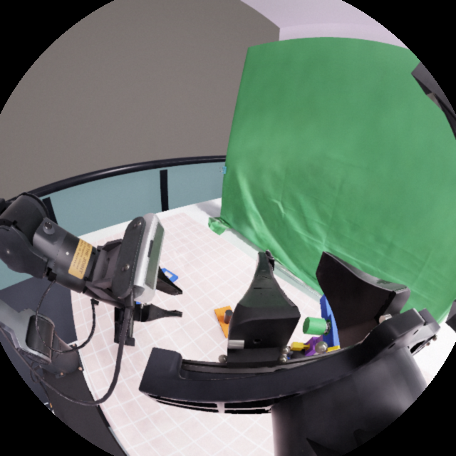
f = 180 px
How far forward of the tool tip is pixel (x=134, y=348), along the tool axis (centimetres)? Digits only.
6.0
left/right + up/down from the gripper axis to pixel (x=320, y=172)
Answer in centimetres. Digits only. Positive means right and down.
(21.1, -4.6)
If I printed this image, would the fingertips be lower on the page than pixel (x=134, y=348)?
Nope
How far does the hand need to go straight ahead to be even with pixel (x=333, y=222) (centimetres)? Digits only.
33.0
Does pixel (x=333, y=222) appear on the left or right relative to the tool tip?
right
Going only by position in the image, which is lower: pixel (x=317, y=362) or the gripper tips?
Pixel (x=317, y=362)
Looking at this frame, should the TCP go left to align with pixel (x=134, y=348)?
Yep
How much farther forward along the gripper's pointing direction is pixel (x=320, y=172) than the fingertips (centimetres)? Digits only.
38.0
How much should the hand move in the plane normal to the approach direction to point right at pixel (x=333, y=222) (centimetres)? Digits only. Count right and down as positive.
(25.4, 9.2)
